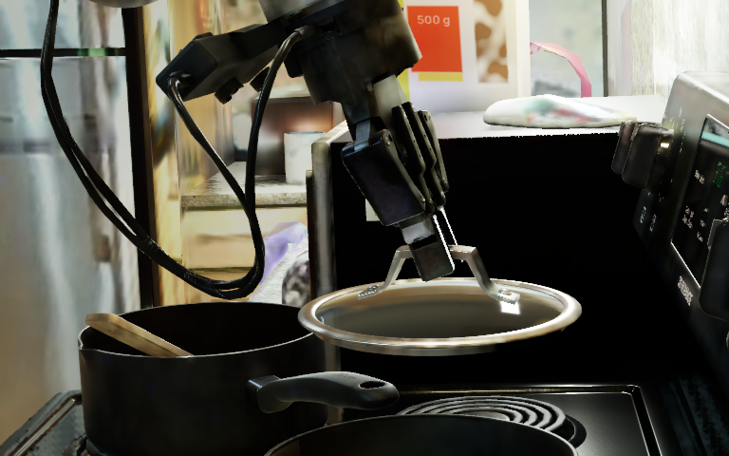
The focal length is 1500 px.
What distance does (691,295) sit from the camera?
0.97m

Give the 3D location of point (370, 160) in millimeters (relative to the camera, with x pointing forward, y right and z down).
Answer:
(870, 4, -39)

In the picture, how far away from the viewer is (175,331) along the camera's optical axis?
53.19 inches

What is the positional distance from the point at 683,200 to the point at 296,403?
1.123 ft

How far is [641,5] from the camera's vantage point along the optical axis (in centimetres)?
258.9

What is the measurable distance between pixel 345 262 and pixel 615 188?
0.27 meters

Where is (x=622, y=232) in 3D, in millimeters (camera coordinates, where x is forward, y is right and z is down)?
(1435, 246, 4)

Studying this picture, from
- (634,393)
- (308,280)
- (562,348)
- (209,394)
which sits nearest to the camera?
(209,394)

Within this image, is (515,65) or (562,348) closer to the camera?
(562,348)

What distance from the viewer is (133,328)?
1.10 metres

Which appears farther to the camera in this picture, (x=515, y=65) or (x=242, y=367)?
(x=515, y=65)

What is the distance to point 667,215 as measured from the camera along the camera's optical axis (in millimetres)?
1170

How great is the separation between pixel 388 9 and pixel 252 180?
0.496ft

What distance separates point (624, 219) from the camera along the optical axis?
143.3cm

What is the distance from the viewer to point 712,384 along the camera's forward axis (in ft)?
3.66

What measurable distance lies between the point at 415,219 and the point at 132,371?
13.88 inches

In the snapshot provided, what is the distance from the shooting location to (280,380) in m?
1.12
